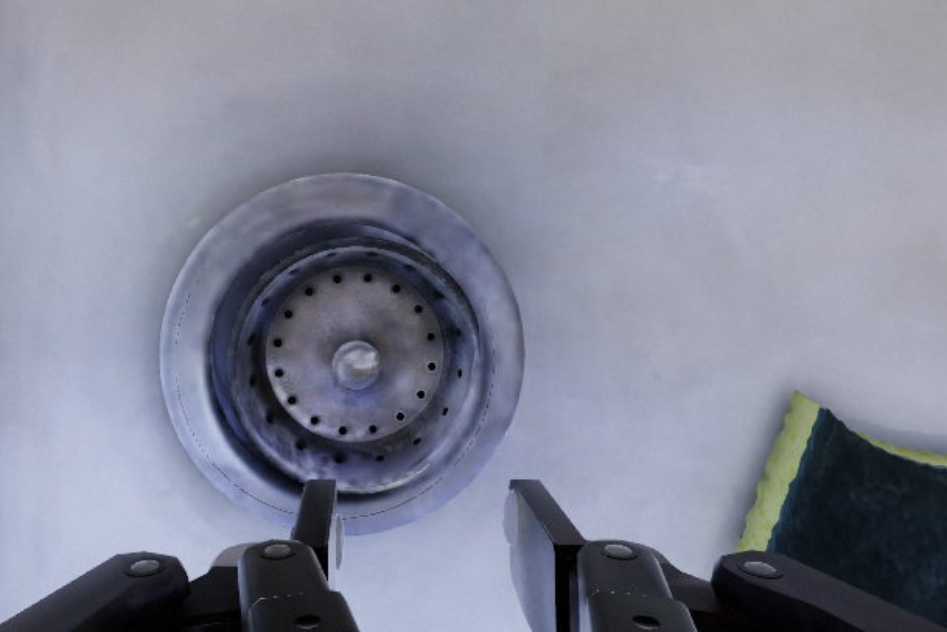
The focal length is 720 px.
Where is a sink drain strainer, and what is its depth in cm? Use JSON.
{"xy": [344, 318], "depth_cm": 24.3}
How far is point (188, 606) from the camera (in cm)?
10.4
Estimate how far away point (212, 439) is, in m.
0.229
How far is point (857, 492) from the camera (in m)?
0.203
